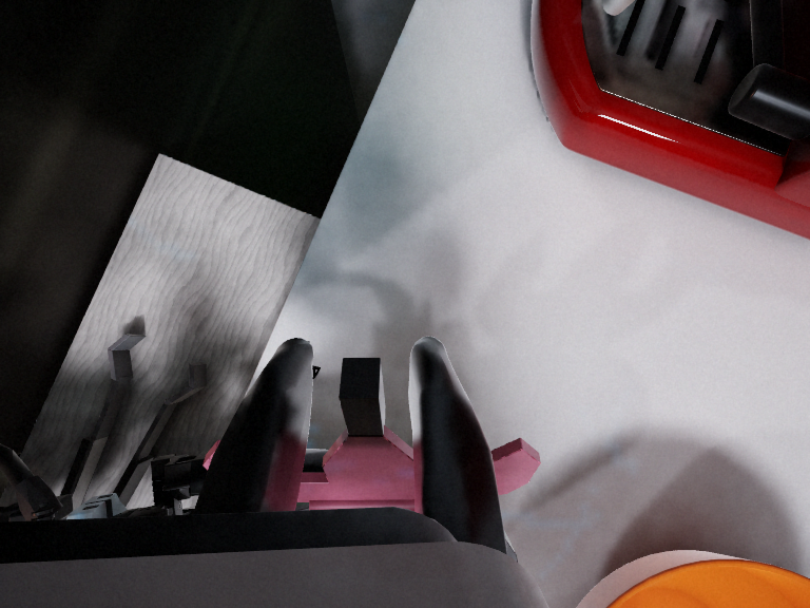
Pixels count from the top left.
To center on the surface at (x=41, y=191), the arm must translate left.
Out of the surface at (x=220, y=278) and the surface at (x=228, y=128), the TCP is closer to the surface at (x=220, y=278).
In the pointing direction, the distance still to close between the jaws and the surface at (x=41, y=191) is 12 centimetres.
